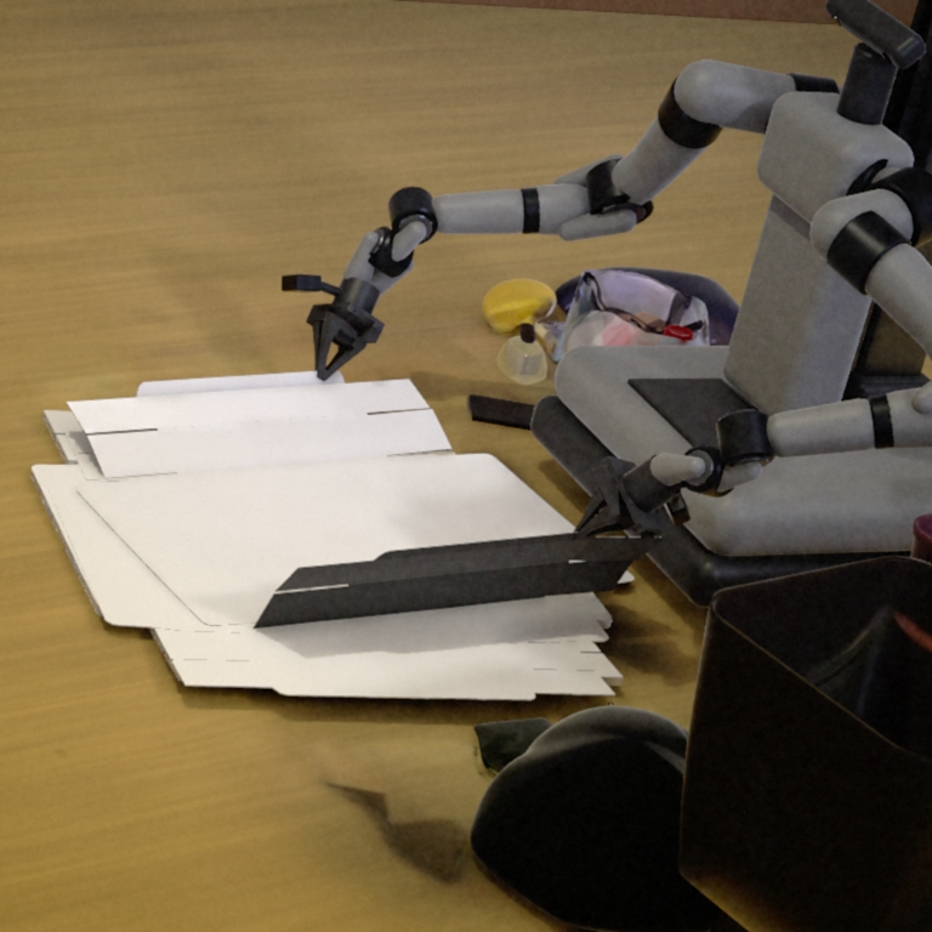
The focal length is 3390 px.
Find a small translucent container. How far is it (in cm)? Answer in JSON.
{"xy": [532, 364], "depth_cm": 490.2}
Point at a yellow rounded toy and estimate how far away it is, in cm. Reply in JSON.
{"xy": [500, 308], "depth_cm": 505.3}
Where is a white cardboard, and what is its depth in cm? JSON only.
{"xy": [289, 523], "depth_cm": 433.1}
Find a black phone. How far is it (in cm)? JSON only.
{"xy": [486, 408], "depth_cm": 478.8}
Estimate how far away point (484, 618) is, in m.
4.201
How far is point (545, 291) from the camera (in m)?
5.096
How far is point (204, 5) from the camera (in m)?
6.139
